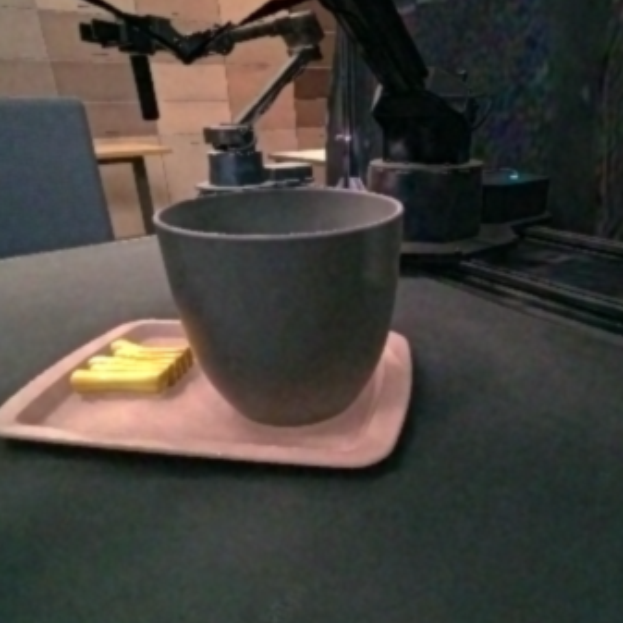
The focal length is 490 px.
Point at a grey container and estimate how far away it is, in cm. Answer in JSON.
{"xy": [315, 291], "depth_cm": 20.6}
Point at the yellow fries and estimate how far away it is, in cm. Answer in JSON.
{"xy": [154, 374], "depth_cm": 28.7}
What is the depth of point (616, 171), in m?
0.58
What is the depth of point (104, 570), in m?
0.18
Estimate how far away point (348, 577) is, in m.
0.18
